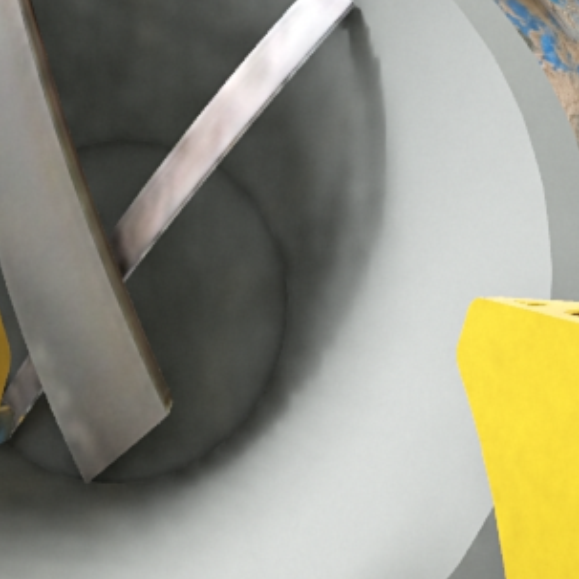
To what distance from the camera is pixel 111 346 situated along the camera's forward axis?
0.773 ft

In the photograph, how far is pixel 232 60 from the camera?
11.13 inches

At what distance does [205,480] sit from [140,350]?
0.364ft

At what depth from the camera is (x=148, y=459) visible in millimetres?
316

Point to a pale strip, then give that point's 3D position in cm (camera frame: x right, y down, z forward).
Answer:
(258, 75), at (-1.3, -11.0, 20.0)

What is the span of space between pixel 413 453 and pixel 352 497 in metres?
0.035

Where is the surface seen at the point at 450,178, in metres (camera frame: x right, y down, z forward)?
(0.070, -0.046, 0.171)

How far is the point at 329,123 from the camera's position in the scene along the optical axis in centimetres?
26.1

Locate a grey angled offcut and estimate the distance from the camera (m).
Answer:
(65, 251), 0.213 m

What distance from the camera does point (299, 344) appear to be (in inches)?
12.62

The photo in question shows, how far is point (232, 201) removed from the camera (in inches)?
14.94

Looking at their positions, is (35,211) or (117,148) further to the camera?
(117,148)

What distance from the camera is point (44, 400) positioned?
1.055ft

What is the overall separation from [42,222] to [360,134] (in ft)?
0.630

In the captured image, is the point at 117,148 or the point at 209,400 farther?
the point at 117,148

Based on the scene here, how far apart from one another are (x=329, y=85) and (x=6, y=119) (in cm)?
19.5

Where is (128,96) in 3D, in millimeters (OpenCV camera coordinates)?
(-141, -173, 333)

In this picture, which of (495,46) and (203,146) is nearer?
(495,46)

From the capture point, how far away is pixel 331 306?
0.942ft
